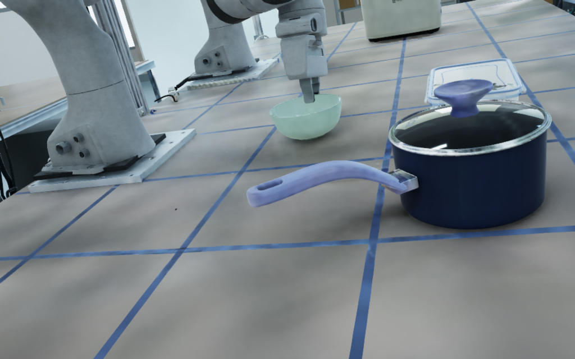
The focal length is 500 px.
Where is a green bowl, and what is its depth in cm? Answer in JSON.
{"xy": [319, 111], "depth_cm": 85.4}
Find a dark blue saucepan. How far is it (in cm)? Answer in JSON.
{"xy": [454, 193], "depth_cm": 51.5}
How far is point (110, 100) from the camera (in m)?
0.909
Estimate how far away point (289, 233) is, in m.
0.606
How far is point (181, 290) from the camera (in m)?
0.541
